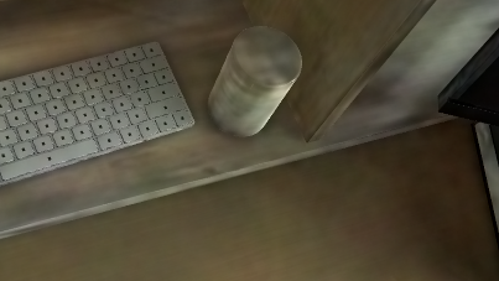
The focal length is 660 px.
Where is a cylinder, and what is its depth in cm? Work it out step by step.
Position in the image: (264, 69)
Edge pixels: (219, 128), (283, 32)
Size in the image = sqrt((283 - 219)**2 + (128 - 32)**2) = 115 px
True size ~ 11.0 cm
Depth = focal length * true size / size in the image = 660 * 11.0 / 115 = 63.1 cm
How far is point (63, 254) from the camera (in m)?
0.603
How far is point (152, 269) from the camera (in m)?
0.616
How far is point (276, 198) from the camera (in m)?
0.670
